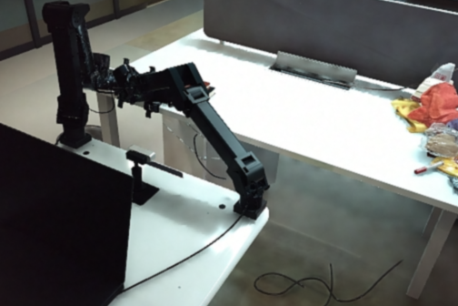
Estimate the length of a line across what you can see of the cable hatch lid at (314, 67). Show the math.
Real span ≈ 36.9 cm
Edges: (276, 58), (355, 78)
Span in the image = √((355 - 276)² + (78 - 58)²) = 81 px
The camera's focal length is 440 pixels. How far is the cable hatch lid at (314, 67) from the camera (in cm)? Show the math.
Distance from the camera = focal length × real span / span in the image = 440 × 36.9 / 81 = 200.4 cm
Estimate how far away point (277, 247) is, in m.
2.118
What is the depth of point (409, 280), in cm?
201.0
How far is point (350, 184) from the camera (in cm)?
256.9
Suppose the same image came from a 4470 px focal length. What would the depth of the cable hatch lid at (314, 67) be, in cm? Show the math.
Distance from the camera = focal length × real span / span in the image = 4470 × 36.9 / 81 = 2036.3 cm
